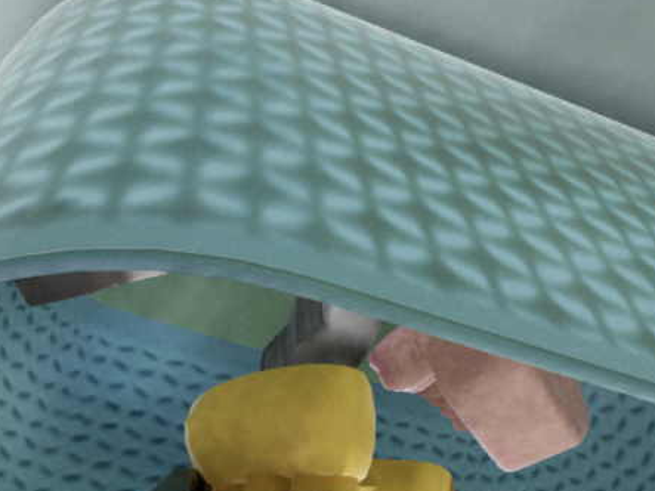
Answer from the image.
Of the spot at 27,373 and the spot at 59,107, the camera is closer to the spot at 59,107.
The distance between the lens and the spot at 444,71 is 5.0 in.
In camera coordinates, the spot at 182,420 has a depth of 7.7 in.
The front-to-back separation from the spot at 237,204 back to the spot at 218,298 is 4.5 in.
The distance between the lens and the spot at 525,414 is 6.3 in.
